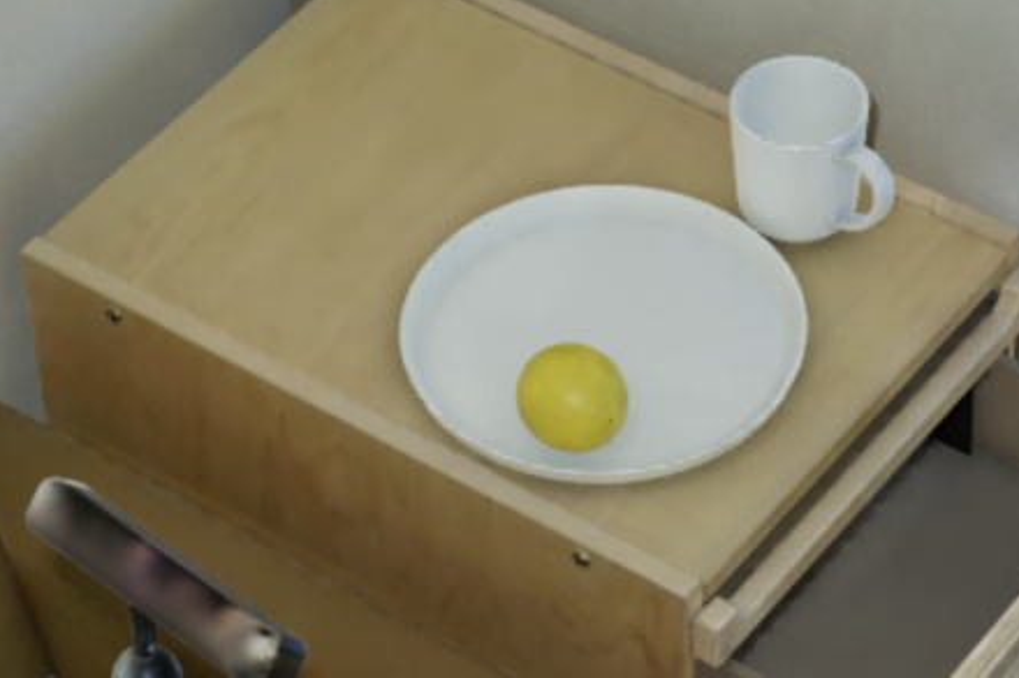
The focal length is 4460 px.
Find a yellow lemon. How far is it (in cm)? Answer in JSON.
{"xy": [552, 401], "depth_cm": 278.8}
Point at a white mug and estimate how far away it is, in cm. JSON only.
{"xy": [818, 163], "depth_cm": 290.4}
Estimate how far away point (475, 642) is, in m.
2.92
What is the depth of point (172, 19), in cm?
336.4
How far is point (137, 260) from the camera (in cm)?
296.8
